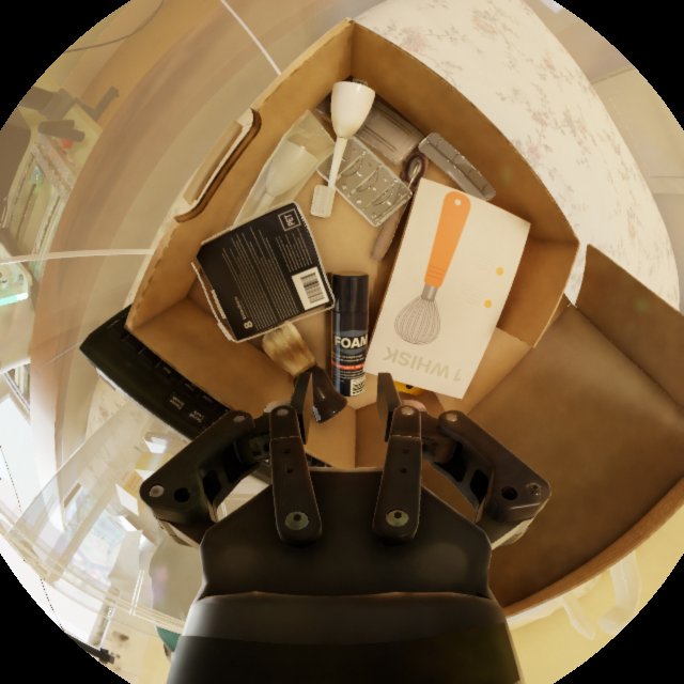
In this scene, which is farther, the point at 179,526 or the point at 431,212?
the point at 431,212

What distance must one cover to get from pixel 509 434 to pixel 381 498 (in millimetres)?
260

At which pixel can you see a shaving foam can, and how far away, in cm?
(351, 355), 25.9 cm

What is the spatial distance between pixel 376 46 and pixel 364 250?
0.185m

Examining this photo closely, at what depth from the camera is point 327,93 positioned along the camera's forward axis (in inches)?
7.17

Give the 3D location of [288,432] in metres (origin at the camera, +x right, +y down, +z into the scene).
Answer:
(-0.020, 0.034, 0.100)

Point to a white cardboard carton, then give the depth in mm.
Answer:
(452, 265), 223 mm

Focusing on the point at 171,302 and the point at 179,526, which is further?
the point at 171,302

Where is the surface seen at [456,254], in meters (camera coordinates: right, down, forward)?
(0.100, -0.076, 0.219)

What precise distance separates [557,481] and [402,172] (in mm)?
340

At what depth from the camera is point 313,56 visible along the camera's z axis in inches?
4.24

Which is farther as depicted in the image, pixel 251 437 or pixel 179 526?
pixel 251 437

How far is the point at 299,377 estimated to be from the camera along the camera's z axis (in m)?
0.148

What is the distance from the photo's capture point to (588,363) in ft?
0.688

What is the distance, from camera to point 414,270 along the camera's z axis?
23.1cm

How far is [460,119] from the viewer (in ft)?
0.482

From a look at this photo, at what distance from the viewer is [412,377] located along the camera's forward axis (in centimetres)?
26.7

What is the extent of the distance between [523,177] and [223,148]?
209 mm

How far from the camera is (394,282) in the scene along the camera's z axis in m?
0.237
